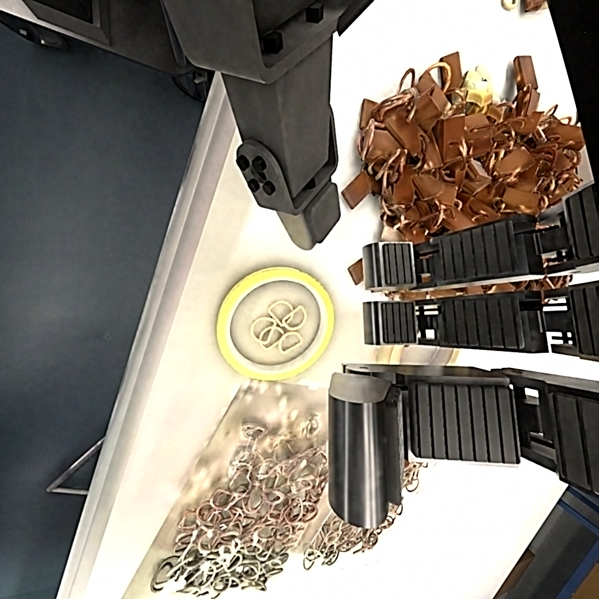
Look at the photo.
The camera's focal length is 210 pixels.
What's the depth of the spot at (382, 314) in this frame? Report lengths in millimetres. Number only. 103
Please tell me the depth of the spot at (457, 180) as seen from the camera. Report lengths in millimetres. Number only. 156
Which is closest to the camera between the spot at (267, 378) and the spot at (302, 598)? spot at (267, 378)
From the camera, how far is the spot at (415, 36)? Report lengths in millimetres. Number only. 143
